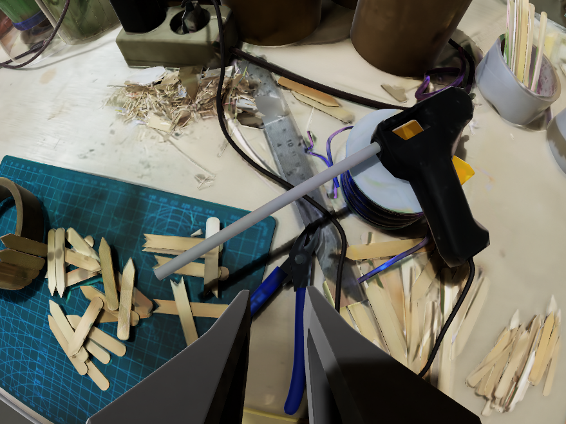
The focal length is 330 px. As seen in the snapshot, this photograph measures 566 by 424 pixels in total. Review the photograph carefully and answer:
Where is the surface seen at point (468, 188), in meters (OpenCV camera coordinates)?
(0.162, -0.021, 0.256)

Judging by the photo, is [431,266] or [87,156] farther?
[87,156]

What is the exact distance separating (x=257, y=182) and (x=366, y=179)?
0.290 feet

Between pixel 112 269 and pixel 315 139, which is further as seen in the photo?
pixel 315 139

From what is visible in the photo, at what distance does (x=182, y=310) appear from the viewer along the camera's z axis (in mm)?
221

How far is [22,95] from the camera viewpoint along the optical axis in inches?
11.33

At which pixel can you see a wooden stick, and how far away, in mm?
[113,295], 219 mm

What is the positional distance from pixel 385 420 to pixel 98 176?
284 millimetres

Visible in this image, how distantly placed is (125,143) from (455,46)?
1.161 ft

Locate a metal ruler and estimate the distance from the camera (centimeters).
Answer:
(271, 104), 26.9 centimeters

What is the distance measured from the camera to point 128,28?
24.6 cm

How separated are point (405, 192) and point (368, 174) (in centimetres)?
2.8

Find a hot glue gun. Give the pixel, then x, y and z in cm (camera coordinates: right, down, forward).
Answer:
(433, 135), at (9.6, -4.9, 19.2)

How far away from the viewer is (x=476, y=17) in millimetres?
321

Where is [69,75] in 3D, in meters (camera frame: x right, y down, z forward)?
(-0.238, -0.154, 0.292)

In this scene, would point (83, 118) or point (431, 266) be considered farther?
point (83, 118)

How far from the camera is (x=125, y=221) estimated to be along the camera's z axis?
24.4 centimetres

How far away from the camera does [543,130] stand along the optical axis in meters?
0.28

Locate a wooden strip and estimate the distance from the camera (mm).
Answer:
(212, 278), 225 mm

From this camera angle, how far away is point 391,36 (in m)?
0.24

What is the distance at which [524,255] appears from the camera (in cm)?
23.9
